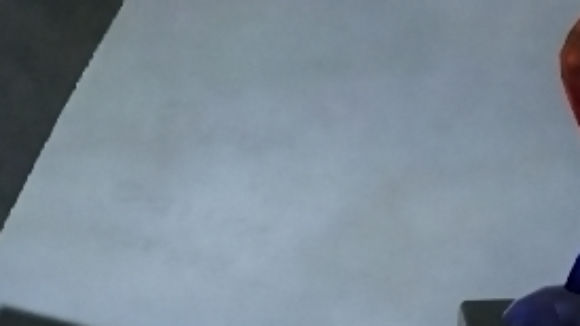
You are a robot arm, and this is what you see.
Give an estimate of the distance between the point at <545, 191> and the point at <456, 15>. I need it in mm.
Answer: 34 mm.
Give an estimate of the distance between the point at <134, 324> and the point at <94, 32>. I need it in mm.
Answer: 51 mm.
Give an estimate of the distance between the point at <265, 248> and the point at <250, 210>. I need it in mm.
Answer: 8 mm.
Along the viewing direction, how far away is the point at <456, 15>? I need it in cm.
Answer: 18.9 cm.
